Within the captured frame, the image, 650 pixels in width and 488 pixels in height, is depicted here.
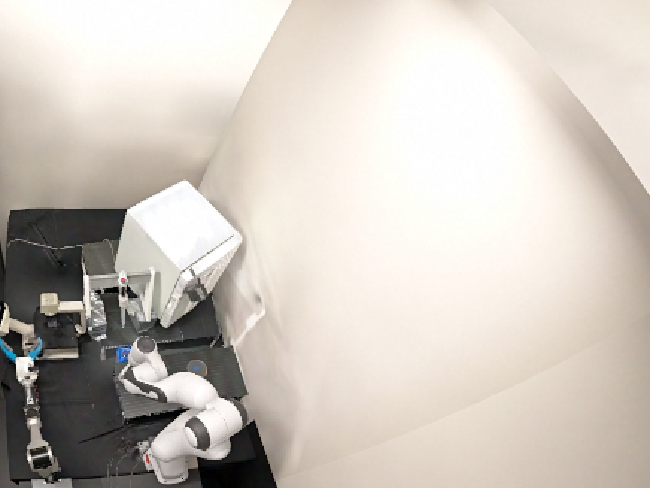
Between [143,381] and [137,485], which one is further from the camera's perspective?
[137,485]

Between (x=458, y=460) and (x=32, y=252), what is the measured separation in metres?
2.13

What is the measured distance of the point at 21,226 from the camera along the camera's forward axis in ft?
6.35

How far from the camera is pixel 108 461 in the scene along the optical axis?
1543 mm

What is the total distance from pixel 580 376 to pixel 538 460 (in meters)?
0.22

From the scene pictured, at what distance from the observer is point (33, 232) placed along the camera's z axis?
195.6 cm

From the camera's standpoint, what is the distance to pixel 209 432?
116.8 centimetres

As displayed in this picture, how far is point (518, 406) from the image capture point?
0.84m

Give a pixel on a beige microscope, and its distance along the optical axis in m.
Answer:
(64, 330), 1.617 m

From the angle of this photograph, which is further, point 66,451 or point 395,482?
point 66,451

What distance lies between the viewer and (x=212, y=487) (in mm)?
2324

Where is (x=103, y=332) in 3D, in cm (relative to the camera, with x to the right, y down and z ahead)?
(-96.9, 36.3, 170.3)

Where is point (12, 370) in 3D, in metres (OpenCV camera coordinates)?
(-1.403, 0.523, 1.537)

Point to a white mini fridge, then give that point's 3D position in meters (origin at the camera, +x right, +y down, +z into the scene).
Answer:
[175, 249], at (-0.580, 0.016, 1.621)

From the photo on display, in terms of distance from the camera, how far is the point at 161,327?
6.215ft

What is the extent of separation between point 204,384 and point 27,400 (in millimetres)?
776

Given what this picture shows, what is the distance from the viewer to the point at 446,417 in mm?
1004

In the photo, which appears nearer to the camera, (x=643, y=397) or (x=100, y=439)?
(x=643, y=397)

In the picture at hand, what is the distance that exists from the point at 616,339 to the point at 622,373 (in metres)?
0.07
